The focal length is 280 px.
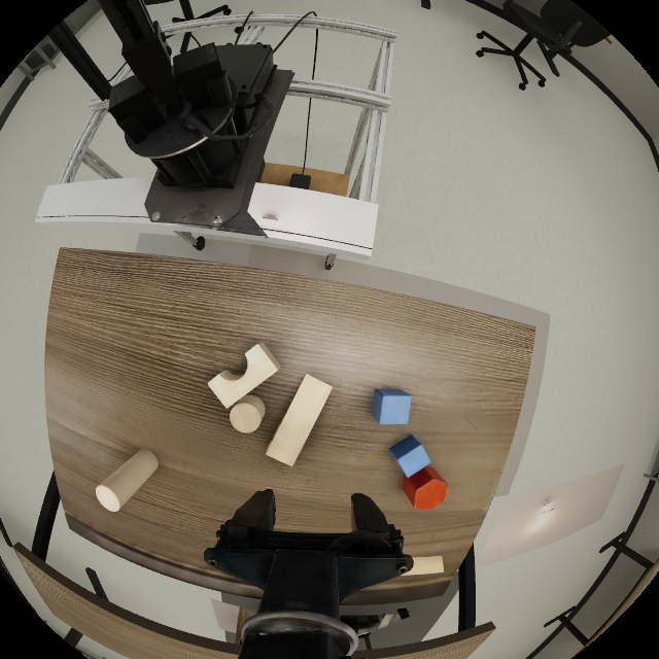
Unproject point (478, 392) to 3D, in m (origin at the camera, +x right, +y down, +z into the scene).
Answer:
(0.171, 0.073, 0.288)

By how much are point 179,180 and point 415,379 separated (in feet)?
1.041

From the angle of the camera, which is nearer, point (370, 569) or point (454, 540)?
point (370, 569)

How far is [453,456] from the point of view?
28.6 cm

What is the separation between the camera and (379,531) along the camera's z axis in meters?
0.115

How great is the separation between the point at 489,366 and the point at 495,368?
1.0cm

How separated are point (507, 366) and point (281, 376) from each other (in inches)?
10.31

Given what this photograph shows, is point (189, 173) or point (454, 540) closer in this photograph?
point (189, 173)

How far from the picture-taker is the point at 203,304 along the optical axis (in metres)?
0.261

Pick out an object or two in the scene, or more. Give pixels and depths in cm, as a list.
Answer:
- natural wood arch block (227, 385): 23.5 cm
- tall natural wood cylinder (133, 475): 20.5 cm
- blue cube (406, 455): 25.1 cm
- short natural wood cylinder (252, 414): 23.7 cm
- red hexagonal block (421, 492): 24.1 cm

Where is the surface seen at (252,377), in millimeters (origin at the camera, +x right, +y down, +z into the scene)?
(-67, 42, 237)

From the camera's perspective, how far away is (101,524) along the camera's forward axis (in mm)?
245

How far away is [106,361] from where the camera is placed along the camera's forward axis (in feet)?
0.821

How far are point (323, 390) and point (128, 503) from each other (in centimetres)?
30.6

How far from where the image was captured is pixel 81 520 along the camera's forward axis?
0.789 feet

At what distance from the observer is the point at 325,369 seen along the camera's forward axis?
0.893 feet

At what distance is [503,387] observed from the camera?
29.1 centimetres

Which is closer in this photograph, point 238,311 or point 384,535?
point 384,535
